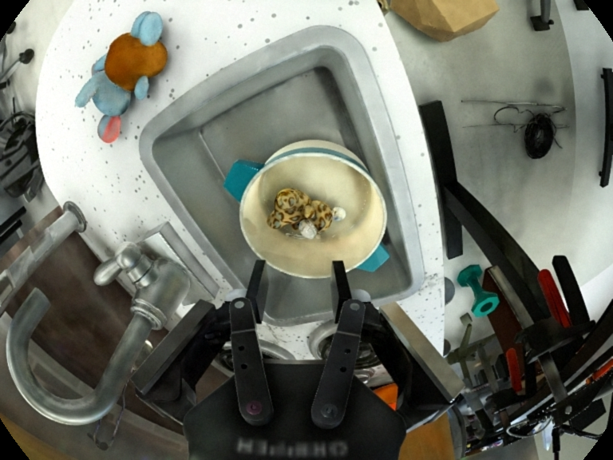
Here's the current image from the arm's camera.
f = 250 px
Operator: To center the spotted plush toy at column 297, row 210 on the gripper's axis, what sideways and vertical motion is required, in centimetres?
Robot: 0.4 cm to the left and 1.1 cm up.
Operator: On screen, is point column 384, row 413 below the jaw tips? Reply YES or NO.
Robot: YES.
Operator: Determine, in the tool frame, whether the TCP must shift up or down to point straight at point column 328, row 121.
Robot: Up.
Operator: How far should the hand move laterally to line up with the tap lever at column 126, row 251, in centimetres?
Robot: 14.4 cm to the left.
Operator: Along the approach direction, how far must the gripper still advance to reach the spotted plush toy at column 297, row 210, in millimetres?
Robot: ~77 mm.
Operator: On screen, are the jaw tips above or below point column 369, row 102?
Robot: Below.
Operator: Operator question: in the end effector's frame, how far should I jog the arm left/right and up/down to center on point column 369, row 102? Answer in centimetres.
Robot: 4.4 cm to the right and 10.7 cm up.
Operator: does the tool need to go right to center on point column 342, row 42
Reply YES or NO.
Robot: YES.
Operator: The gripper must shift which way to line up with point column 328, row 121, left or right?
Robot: Right.
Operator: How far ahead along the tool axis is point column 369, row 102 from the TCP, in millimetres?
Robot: ~29 mm.
